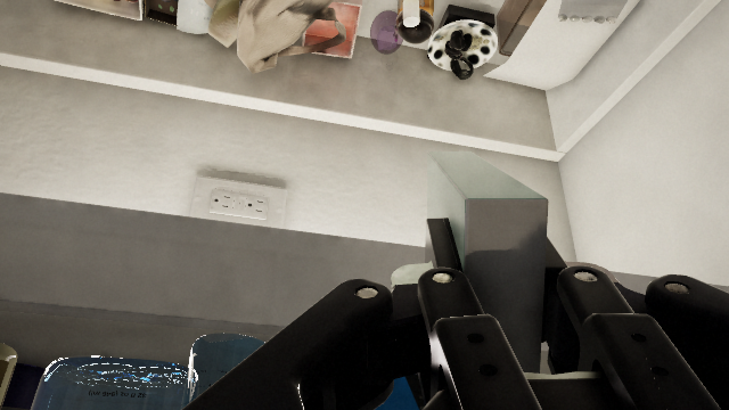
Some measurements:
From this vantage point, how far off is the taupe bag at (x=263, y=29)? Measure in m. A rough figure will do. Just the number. 0.61
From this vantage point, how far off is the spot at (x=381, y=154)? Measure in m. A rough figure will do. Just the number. 0.74
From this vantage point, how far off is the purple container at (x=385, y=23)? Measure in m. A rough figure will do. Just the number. 0.76
